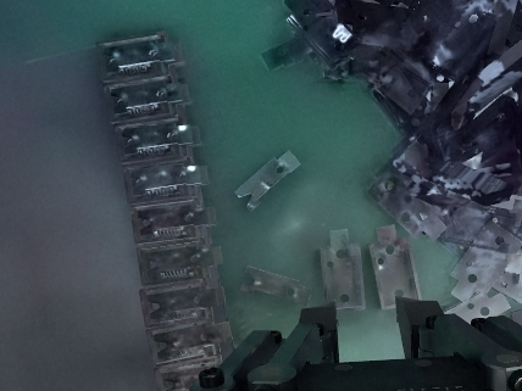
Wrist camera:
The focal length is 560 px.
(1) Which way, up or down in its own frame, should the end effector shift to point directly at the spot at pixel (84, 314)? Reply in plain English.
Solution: In the gripper's frame, the vertical direction toward the spot at pixel (84, 314) is down.
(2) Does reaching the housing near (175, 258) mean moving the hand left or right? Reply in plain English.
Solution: Compared with the jaws, the housing near (175, 258) is off to the left.
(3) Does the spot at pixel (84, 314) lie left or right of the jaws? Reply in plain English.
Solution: To grasp the spot at pixel (84, 314), the jaws have to slide left.
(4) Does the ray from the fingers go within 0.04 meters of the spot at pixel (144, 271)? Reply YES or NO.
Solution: NO.
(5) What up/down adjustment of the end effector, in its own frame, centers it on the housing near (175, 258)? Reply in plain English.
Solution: According to the wrist camera, the housing near (175, 258) sits relative to the claw's center line at 0.015 meters up.
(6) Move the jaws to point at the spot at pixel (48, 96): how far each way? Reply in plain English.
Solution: The planar move that aligns the end effector with the spot at pixel (48, 96) is 0.149 meters to the left and 0.089 meters up.
